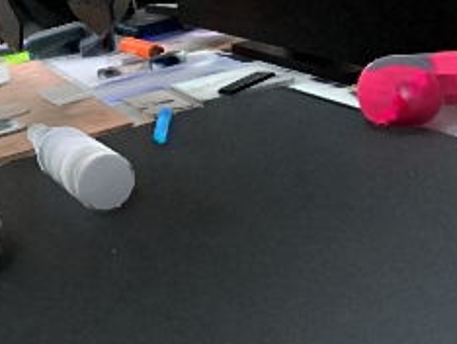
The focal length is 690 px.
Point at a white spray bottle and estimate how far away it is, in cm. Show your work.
Location: (61, 159)
Opposite edges: (64, 187), (93, 139)
Size in the image = sqrt((93 - 64)^2 + (187 - 139)^2) = 56 px
Physical size ≈ 3.0 cm
Depth = focal length * physical size / size in the image = 690 * 3.0 / 56 = 37.0 cm
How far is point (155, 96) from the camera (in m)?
0.548
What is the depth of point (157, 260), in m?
0.297
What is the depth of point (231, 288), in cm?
27.1
